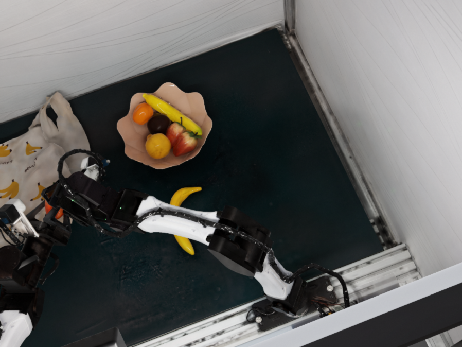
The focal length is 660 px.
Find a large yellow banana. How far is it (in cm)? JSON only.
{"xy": [179, 198], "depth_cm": 169.8}
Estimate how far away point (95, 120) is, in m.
1.825
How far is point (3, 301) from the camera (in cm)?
134.5
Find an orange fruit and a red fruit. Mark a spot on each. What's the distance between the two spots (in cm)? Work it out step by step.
Orange fruit: at (144, 114), depth ≈ 173.6 cm
Red fruit: at (179, 149), depth ≈ 170.9 cm
Gap in the image plane ≈ 13.4 cm
Depth gap = 173.6 - 170.9 = 2.7 cm
Straight-line distance = √(gap in the image plane² + depth gap²) = √(13.4² + 2.7²) = 13.7 cm
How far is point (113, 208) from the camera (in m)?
1.327
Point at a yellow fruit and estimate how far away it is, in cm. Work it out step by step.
Position in the image: (163, 108)
Edges: (143, 94), (202, 134)
Size in the image = √((202 - 143)² + (134 - 94)²) = 71 px
Actual size ≈ 18.3 cm
Distance from the camera = focal length · actual size / size in the image = 660 · 18.3 / 71 = 170.1 cm
